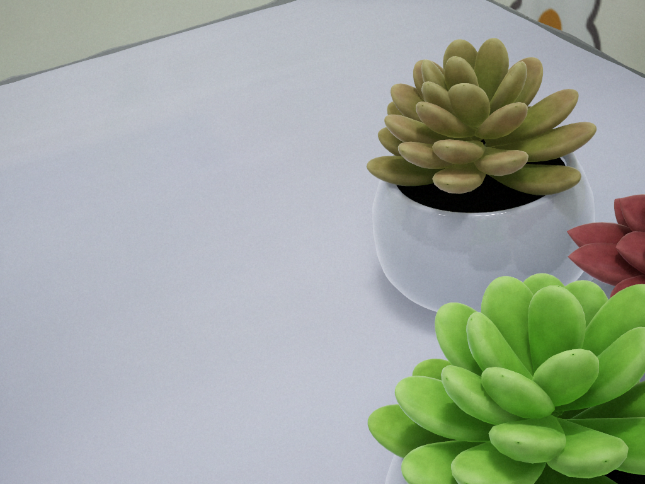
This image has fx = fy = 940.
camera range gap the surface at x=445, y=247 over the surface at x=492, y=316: 0.082m
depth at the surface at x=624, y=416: 0.169m
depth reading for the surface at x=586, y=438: 0.150m
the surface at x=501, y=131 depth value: 0.240m
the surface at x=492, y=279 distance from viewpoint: 0.248m
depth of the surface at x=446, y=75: 0.247m
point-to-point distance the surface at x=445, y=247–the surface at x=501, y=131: 0.034m
